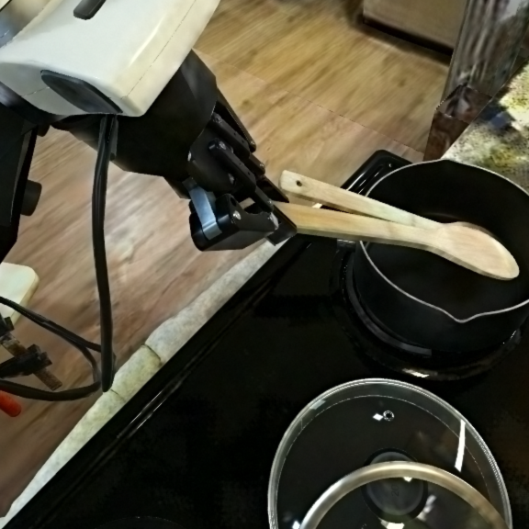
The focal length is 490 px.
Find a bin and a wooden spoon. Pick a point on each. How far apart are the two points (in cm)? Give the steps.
Bin: pixel (503, 22), depth ≈ 166.9 cm
Wooden spoon: pixel (443, 242), depth ≈ 42.6 cm
Gap across the image ≈ 88.3 cm
Depth gap = 166.9 - 42.6 = 124.3 cm
Distance = √(gap across the image² + depth gap²) = √(88.3² + 124.3²) = 152.5 cm
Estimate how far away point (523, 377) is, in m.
0.521
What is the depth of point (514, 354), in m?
0.537
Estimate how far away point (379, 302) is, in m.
0.514
